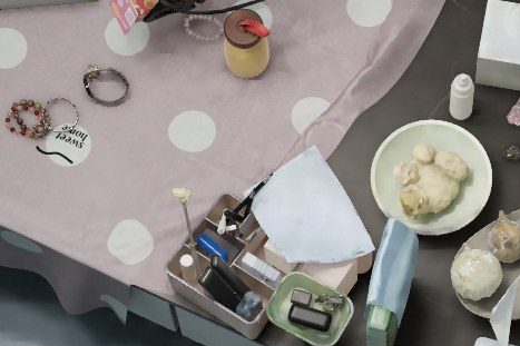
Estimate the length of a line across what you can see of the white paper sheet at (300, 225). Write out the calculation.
Physical size ≈ 13.5 cm
Edge pixels: (274, 243), (347, 195)
Size in pixels = √((347 − 274)² + (243 − 195)²) = 87 px
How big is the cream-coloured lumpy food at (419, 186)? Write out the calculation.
Physical size ≈ 12.0 cm
Edge pixels: (400, 206), (455, 152)
Size in pixels = √((455 − 400)² + (206 − 152)²) = 77 px
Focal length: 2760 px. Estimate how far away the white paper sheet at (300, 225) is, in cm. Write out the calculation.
Depth = focal length × physical size / size in pixels = 2760 × 13.5 / 87 = 428.3 cm
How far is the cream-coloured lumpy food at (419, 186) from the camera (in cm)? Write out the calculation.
Depth = focal length × physical size / size in pixels = 2760 × 12.0 / 77 = 430.1 cm
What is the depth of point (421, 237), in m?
4.309
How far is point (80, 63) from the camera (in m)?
4.399
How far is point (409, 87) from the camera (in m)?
4.384
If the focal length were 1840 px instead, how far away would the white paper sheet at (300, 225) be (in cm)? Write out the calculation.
Depth = focal length × physical size / size in pixels = 1840 × 13.5 / 87 = 285.5 cm
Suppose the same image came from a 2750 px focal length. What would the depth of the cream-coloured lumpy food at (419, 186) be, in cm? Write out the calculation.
Depth = focal length × physical size / size in pixels = 2750 × 12.0 / 77 = 428.6 cm
